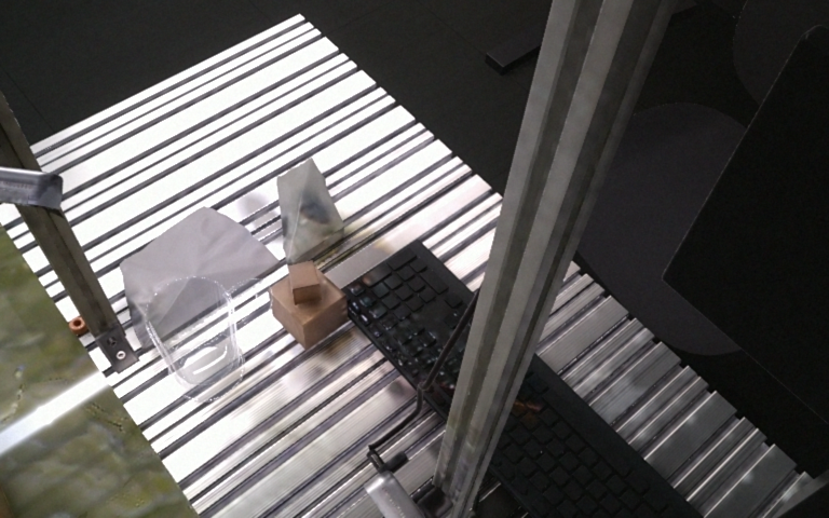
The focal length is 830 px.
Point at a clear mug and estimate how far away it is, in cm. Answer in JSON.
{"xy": [199, 310], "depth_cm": 87.9}
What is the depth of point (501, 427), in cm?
58.8
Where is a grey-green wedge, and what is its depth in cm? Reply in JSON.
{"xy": [310, 198], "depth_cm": 101.3}
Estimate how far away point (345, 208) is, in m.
1.051
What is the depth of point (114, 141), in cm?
109.3
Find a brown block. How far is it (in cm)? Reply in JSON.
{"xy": [300, 295], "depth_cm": 88.8}
